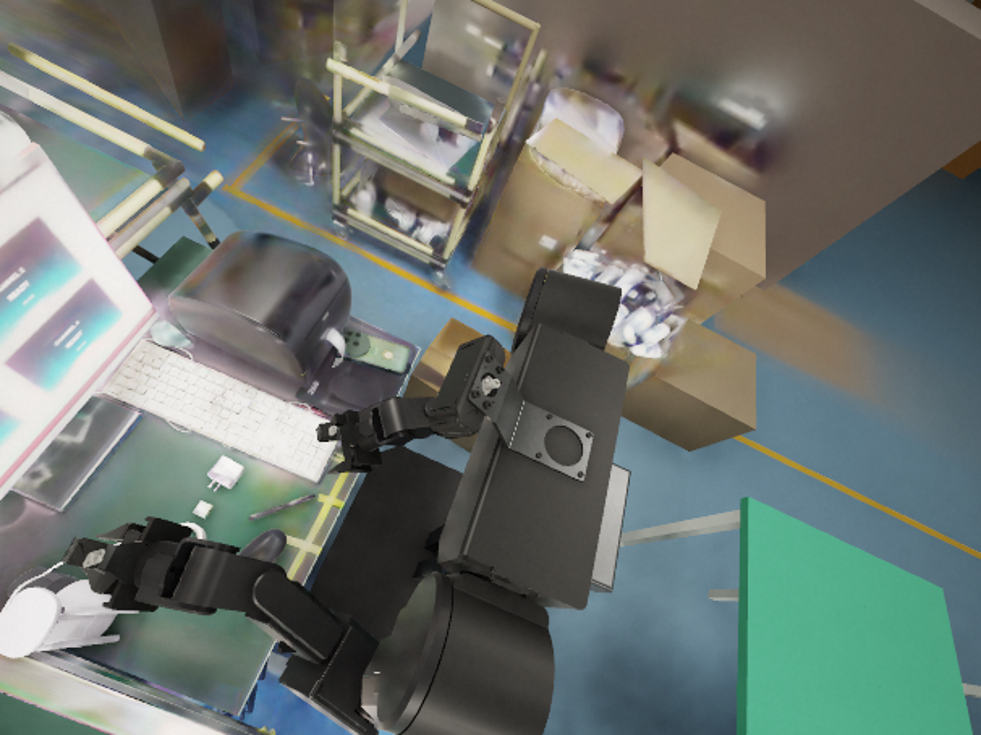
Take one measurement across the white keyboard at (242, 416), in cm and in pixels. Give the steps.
Real size ≈ 44.3 cm
Endpoints: (123, 363), (329, 456)
Apparent size = √((329 - 123)² + (456 - 363)²) = 226 px
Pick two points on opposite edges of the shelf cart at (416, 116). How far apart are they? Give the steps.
Real size ≈ 60.7 cm
Endpoints: (333, 77), (493, 153)
Apparent size = √((493 - 333)² + (153 - 77)²) = 177 px
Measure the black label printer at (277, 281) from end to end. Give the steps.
Real size ≈ 26.4 cm
Endpoints: (242, 357), (296, 241)
Apparent size = √((296 - 242)² + (357 - 241)²) = 128 px
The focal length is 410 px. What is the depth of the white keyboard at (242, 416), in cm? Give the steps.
Distance from the camera = focal length × real size / apparent size = 410 × 44.3 / 226 = 80.4 cm
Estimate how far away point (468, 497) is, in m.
0.385
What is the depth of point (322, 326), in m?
0.815
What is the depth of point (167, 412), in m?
0.798
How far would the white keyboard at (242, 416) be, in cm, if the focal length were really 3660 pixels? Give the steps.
Distance from the camera = focal length × real size / apparent size = 3660 × 44.3 / 226 = 717.4 cm
